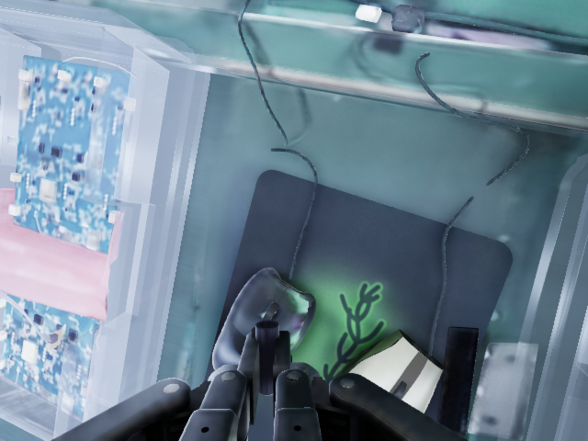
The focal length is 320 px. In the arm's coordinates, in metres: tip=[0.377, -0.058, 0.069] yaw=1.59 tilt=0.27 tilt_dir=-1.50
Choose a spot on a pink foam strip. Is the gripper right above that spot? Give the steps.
Pink foam strip: at (34, 275)
Spot straight below the gripper: (312, 284)
Gap right in the image ≈ -0.223 m
Gap up in the image ≈ 0.012 m
Image right, in the arm's axes = (cos(yaw), sin(yaw)) = (cos(1.59), sin(1.59)) = (-0.019, 1.000)
Image up, in the arm's axes = (-sin(yaw), cos(yaw)) = (-1.000, -0.019)
Move = gap right × image right + gap up × image up = -0.223 × (-0.019, 1.000) + 0.012 × (-1.000, -0.019) = (-0.008, -0.223) m
New position = tip + move = (0.377, -0.058) + (-0.008, -0.223) = (0.369, -0.281) m
Length of the move = √((-0.008)² + (-0.223)²) = 0.223 m
Lined up (within 0.02 m)? 0.223 ≥ 0.02, so no
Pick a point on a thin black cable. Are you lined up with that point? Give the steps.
Thin black cable: at (417, 69)
Spot straight below the gripper: (312, 284)
Gap right in the image ≈ 0.076 m
Gap up in the image ≈ 0.159 m
Image right, in the arm's axes = (cos(yaw), sin(yaw)) = (cos(1.59), sin(1.59)) = (-0.019, 1.000)
Image up, in the arm's axes = (-sin(yaw), cos(yaw)) = (-1.000, -0.019)
Move = gap right × image right + gap up × image up = 0.076 × (-0.019, 1.000) + 0.159 × (-1.000, -0.019) = (-0.160, 0.073) m
New position = tip + move = (0.377, -0.058) + (-0.160, 0.073) = (0.217, 0.015) m
Length of the move = √((-0.160)² + 0.073²) = 0.176 m
Lined up (within 0.02 m)? 0.176 ≥ 0.02, so no
